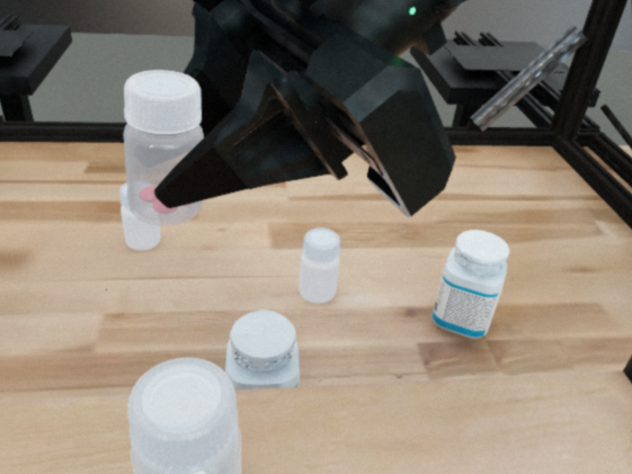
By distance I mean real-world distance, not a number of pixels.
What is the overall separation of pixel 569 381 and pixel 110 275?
397 mm

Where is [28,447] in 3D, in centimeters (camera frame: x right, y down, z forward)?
(-10.9, 8.0, 21.6)

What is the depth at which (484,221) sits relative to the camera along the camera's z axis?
63.7 centimetres

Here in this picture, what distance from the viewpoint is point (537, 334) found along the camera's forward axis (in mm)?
497

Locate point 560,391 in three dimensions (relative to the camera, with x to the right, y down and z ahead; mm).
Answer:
(109, 69, 258)

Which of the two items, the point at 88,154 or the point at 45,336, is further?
the point at 88,154

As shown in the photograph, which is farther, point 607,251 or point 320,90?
point 607,251

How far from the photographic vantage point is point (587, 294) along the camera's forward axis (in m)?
0.546

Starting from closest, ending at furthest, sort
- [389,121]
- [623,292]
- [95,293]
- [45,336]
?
[389,121], [45,336], [95,293], [623,292]

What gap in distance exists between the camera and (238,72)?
274 mm

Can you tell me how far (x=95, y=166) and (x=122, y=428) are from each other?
1.673 ft

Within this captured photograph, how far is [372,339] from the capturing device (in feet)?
1.568

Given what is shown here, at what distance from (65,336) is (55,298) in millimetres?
48

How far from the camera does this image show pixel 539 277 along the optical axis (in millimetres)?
562

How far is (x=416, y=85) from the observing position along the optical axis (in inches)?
7.05

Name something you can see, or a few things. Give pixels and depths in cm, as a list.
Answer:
- small white medicine bottle [314,285]: 49.4 cm

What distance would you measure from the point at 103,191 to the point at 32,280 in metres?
0.154

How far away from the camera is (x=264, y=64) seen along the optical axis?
0.211m
